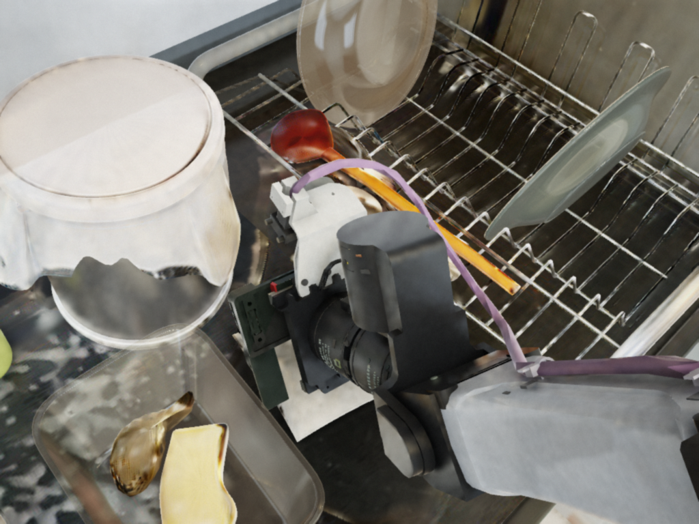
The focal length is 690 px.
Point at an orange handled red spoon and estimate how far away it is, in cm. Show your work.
Position in the image: (308, 125)
Endpoints: (271, 137), (332, 135)
Apparent span = sqrt((332 - 271)^2 + (137 - 135)^2) = 61 px
Physical span: about 5.9 cm
Depth = focal length * physical span / apparent span = 690 * 5.9 / 61 = 66.7 cm
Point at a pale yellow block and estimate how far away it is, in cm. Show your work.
Position in the image: (197, 489)
Endpoints: (160, 480), (223, 473)
Apparent span = sqrt((223 - 160)^2 + (480 - 473)^2) = 63 px
Physical span: about 4.8 cm
Depth = focal length * physical span / apparent span = 690 * 4.8 / 63 = 52.6 cm
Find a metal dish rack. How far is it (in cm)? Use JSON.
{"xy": [685, 290], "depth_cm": 54.8}
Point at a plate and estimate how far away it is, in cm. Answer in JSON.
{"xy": [560, 180], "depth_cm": 57.7}
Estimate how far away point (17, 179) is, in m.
0.485
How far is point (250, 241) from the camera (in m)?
0.714
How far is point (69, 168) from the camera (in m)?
0.491
